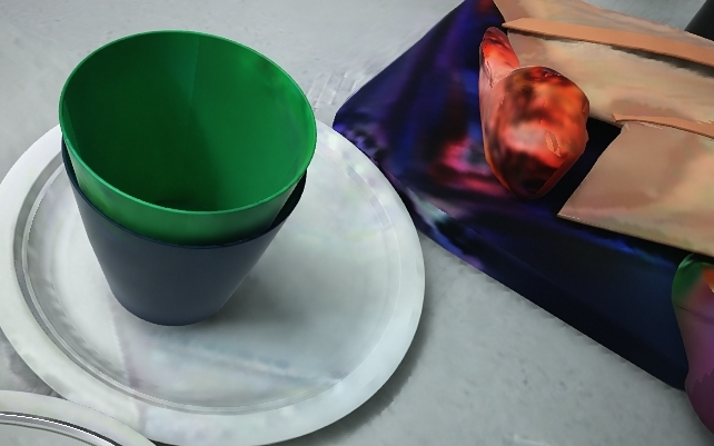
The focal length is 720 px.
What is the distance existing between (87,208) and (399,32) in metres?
0.277

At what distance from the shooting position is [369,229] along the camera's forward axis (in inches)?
13.37

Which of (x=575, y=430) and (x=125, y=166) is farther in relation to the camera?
(x=575, y=430)

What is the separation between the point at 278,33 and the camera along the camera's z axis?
419 millimetres

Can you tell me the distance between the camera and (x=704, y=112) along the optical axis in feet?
1.229

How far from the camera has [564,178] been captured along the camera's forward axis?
0.374 m

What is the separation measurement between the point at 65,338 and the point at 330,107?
0.190 metres

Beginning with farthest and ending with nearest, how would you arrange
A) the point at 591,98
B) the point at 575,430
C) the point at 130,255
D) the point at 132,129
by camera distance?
the point at 591,98
the point at 575,430
the point at 132,129
the point at 130,255

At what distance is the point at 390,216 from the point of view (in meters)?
0.338

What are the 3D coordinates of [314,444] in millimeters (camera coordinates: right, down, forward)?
(-17, 86, 278)

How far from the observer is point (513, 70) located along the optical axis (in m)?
0.369

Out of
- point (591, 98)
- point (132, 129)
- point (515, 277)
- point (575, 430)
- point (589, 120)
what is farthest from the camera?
point (589, 120)

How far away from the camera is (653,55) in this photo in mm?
404

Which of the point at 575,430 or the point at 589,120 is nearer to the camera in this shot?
the point at 575,430

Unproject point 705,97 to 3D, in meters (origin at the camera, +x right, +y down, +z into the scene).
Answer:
(0.186, -0.067, 0.383)

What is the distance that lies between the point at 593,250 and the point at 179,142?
200 mm

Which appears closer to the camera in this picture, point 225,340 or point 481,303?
point 225,340

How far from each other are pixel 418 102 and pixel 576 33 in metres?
0.107

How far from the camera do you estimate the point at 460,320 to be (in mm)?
331

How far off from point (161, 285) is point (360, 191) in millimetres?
127

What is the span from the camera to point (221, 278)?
250 mm

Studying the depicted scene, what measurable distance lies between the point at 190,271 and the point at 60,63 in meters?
0.182

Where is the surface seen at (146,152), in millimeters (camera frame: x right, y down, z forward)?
(-82, -27, 281)
